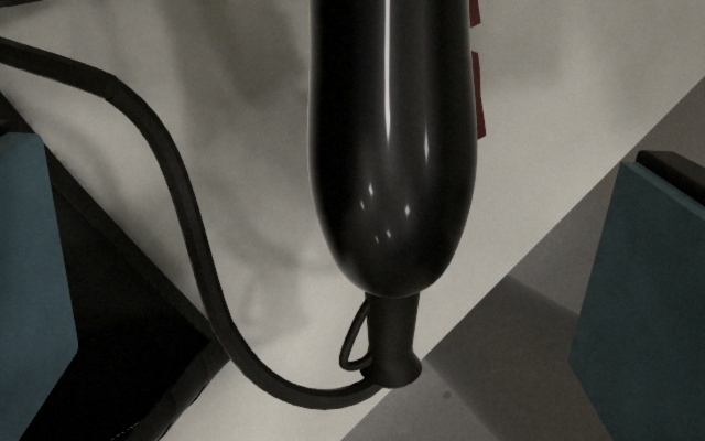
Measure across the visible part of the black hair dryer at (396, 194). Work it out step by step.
Actual size ≈ 3.8 cm
Opposite edges: (312, 194), (472, 194)
Size in pixels = 472 - 312 = 160 px
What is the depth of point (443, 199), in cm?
12.8
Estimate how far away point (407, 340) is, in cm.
15.5
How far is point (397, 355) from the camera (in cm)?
15.6
